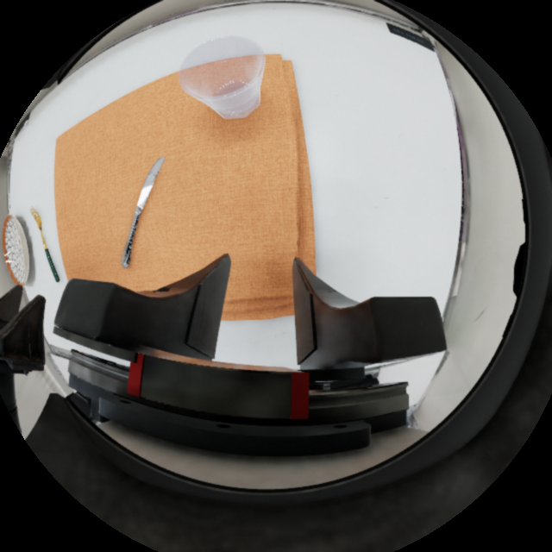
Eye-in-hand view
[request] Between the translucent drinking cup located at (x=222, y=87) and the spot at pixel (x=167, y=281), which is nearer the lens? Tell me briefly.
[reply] The translucent drinking cup located at (x=222, y=87), it seems.
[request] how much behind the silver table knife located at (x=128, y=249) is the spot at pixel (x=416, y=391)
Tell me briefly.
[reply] About 153 millimetres.
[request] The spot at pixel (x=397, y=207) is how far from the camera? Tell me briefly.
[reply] Somewhere near 256 millimetres.
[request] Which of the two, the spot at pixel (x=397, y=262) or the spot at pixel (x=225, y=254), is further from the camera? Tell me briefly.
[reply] I'd go with the spot at pixel (x=397, y=262).
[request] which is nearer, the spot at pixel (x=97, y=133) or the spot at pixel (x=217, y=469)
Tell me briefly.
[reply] I'd say the spot at pixel (x=217, y=469).
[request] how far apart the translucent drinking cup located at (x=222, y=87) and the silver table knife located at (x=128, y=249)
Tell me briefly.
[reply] Roughly 266 millimetres.
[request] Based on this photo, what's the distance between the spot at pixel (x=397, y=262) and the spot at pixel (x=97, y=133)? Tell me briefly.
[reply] Approximately 542 millimetres.
